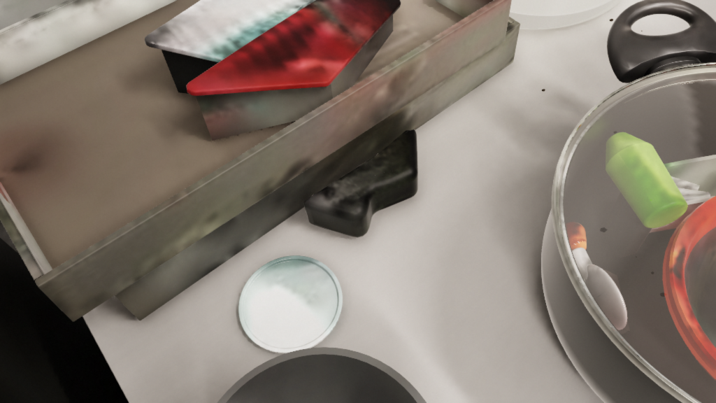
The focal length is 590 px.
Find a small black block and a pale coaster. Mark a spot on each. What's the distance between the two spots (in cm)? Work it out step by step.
Small black block: pixel (353, 194), depth: about 44.6 cm
Pale coaster: pixel (304, 299), depth: about 43.8 cm
Difference in the image plane: about 8.6 cm
Depth difference = 44.6 - 43.8 = 0.8 cm
Total distance = sqrt(difference in the image plane^2 + depth difference^2) = sqrt(8.6^2 + 0.8^2) = 8.6 cm
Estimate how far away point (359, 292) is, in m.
0.440
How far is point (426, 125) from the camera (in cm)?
52.6
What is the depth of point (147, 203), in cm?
41.9
